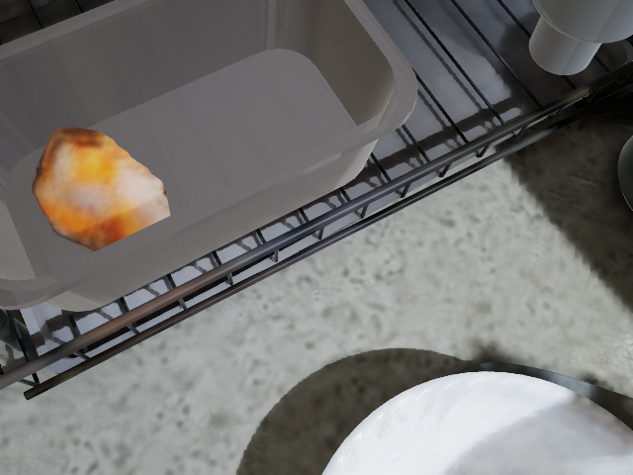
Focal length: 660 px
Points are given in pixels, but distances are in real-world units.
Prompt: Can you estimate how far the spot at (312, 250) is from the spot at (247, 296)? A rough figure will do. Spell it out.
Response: six centimetres

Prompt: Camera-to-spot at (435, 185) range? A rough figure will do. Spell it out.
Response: thirty-six centimetres

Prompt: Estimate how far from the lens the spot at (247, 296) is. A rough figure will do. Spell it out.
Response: thirty-eight centimetres

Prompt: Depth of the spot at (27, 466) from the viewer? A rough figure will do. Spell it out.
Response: thirty-four centimetres

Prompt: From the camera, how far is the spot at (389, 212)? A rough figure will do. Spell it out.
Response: thirty-five centimetres

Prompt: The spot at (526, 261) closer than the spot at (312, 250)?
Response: no

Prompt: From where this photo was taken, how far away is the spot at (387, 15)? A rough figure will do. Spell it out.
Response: forty-two centimetres

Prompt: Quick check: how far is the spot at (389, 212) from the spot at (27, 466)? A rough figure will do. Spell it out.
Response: twenty-three centimetres

